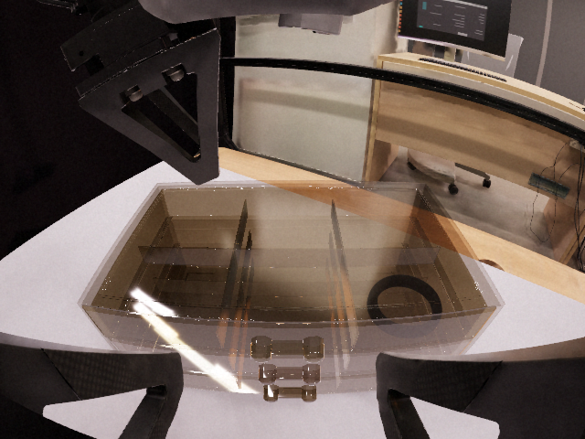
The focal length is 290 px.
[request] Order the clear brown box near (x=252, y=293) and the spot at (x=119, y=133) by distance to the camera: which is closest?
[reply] clear brown box near (x=252, y=293)
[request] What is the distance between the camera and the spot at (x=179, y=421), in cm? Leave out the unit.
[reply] 16.7
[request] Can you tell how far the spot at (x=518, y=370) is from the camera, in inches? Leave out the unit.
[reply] 1.1
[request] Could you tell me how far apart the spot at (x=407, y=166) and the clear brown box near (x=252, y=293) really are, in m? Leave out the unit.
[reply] 1.954
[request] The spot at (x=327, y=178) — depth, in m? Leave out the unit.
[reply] 0.487
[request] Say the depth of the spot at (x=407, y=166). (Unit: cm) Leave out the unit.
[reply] 188.0
